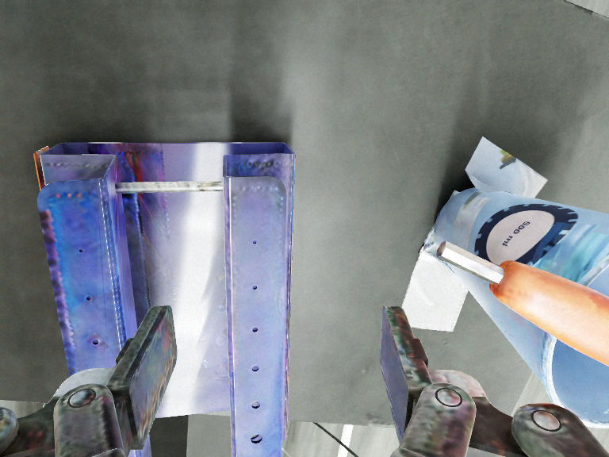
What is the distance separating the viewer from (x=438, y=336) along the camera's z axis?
1.083ft

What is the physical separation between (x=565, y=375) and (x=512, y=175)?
0.132m

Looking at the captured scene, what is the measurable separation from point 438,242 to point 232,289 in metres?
0.151

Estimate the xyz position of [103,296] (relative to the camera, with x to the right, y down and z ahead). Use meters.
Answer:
(-0.083, 0.028, 0.185)

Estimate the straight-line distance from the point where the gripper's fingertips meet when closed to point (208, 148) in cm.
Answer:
13.2

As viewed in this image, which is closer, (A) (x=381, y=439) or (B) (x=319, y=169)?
(B) (x=319, y=169)

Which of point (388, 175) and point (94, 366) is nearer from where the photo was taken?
point (94, 366)

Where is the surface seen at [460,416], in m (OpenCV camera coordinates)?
(0.033, 0.039, 0.093)

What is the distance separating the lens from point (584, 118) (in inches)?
11.40

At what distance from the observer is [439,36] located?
25.4cm

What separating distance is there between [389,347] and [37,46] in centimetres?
21.9

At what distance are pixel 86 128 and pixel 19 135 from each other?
0.033 metres

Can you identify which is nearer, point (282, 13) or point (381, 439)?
point (282, 13)

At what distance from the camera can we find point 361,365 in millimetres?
326

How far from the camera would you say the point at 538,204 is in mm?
227

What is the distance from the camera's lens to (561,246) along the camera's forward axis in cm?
18.5

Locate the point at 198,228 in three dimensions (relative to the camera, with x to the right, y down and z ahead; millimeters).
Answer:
(-63, 0, 265)

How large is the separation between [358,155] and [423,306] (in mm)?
122

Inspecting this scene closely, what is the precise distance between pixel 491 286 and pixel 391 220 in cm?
15.6

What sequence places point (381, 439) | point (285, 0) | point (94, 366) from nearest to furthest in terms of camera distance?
point (94, 366) → point (285, 0) → point (381, 439)

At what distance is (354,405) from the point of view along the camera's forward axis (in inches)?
13.32

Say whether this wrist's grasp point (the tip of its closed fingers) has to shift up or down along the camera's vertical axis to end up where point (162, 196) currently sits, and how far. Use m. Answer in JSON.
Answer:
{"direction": "up", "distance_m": 0.049}

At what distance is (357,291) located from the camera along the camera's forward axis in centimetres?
30.3

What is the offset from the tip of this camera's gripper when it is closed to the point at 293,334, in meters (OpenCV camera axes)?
(0.001, 0.042, 0.155)

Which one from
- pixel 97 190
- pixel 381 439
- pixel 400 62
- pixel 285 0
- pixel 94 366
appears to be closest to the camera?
pixel 97 190

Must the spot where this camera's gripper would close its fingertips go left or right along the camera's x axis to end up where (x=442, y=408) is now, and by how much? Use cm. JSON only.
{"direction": "right", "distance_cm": 3.8}

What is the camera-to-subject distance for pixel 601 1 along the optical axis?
1263mm
